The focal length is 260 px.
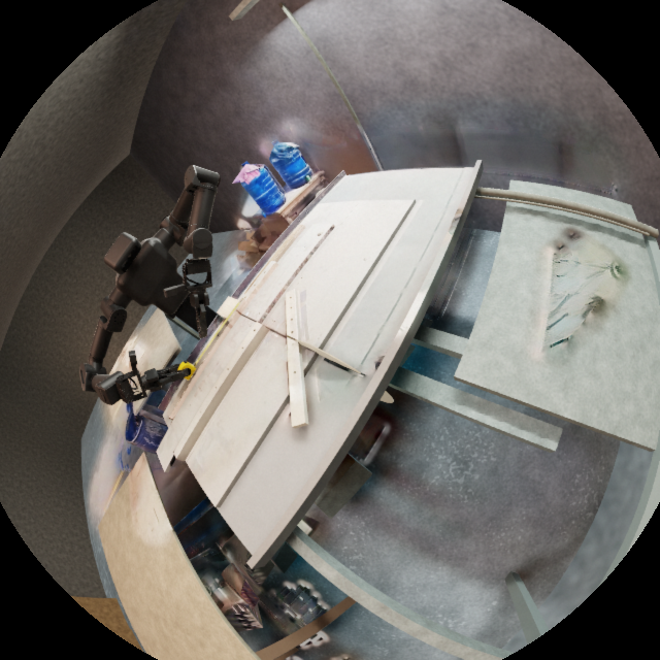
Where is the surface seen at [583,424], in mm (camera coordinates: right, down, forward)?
(588, 219, 357)

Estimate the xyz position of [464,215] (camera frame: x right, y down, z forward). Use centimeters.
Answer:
(44.1, -37.7, 70.2)

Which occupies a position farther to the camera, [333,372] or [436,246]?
[436,246]

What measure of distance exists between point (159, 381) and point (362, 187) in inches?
48.86

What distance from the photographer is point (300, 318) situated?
31.18 inches

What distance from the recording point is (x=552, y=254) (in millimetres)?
597

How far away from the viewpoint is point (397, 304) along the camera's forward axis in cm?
66.5

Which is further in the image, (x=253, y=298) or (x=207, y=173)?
(x=253, y=298)

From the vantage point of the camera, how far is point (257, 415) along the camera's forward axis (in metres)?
0.665

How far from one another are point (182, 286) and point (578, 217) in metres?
1.487

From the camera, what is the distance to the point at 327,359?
68.0 centimetres

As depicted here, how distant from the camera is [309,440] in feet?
1.874

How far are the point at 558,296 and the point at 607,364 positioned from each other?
0.820 feet

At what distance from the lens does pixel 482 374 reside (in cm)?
56.0

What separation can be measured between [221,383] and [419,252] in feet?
2.438

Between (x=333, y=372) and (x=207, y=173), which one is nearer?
(x=333, y=372)

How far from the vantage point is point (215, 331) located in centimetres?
101.5
